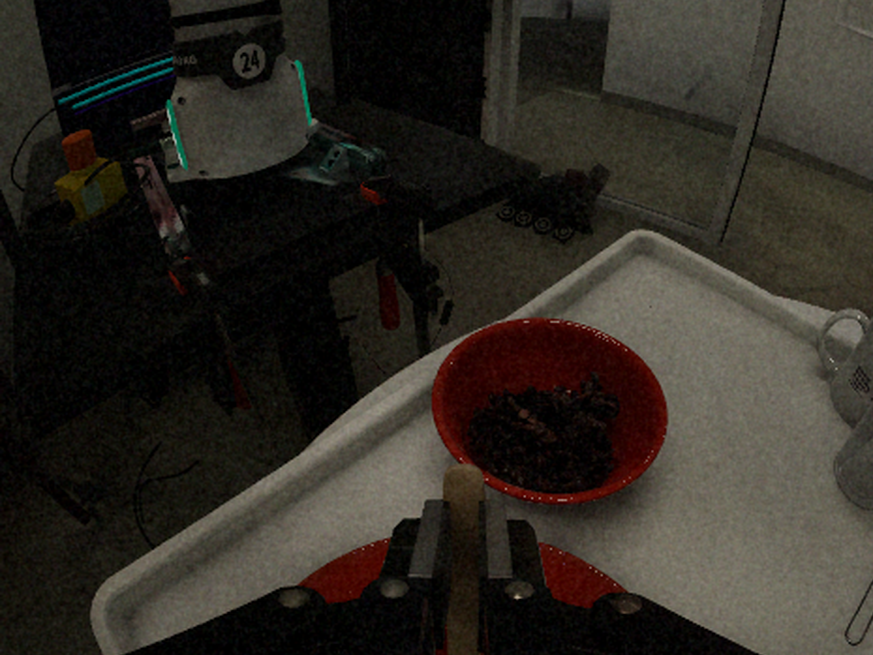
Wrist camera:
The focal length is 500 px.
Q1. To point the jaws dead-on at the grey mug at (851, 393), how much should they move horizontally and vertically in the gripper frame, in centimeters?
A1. Right 34.5 centimeters; down 4.0 centimeters

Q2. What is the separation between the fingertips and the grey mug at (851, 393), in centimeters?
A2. About 42.1 centimeters

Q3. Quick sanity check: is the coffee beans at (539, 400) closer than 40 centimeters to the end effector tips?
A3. Yes

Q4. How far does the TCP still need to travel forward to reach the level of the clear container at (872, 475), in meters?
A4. About 0.154 meters

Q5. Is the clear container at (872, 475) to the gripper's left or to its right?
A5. Right

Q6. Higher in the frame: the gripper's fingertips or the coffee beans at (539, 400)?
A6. The coffee beans at (539, 400)

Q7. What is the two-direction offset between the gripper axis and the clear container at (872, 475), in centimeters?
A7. Right 30.5 centimeters; down 8.3 centimeters

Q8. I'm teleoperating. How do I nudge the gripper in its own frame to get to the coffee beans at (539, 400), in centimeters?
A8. Right 4.8 centimeters; down 3.1 centimeters; forward 23.4 centimeters

